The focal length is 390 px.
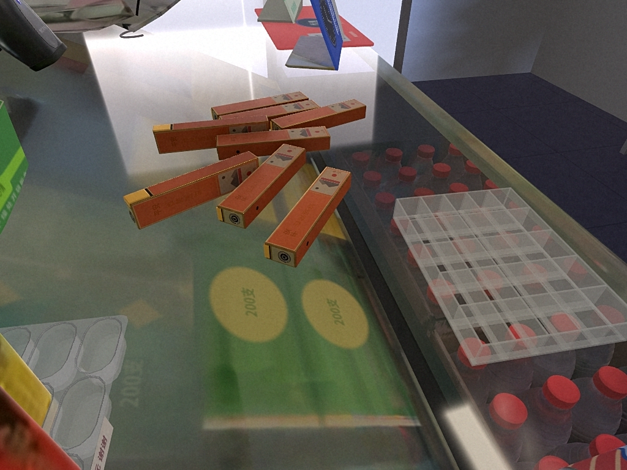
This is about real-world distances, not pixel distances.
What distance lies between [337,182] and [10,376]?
0.18 meters

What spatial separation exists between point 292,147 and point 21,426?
0.703 ft

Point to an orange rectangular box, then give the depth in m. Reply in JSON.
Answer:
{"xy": [311, 223], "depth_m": 0.208}

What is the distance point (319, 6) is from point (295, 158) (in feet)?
0.76

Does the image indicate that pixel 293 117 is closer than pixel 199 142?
No

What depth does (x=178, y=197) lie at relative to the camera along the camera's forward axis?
0.741 ft

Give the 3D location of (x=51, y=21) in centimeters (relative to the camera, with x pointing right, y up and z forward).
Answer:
(-35.2, 28.7, 53.0)

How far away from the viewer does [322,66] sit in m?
0.43

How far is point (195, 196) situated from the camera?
9.16 inches

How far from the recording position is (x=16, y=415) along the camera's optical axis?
93 mm

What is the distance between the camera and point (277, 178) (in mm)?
242

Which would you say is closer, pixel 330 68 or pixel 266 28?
pixel 330 68

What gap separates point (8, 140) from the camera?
0.24 meters

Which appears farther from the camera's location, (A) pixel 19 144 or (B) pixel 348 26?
(B) pixel 348 26

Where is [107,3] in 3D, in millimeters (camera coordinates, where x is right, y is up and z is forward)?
(-287, 322, 550)

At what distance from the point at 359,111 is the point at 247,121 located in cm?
9.7

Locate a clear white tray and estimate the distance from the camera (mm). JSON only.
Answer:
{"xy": [536, 273], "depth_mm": 191}

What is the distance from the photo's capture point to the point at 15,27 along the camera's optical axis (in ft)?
1.28

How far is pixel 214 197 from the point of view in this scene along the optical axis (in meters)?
0.24
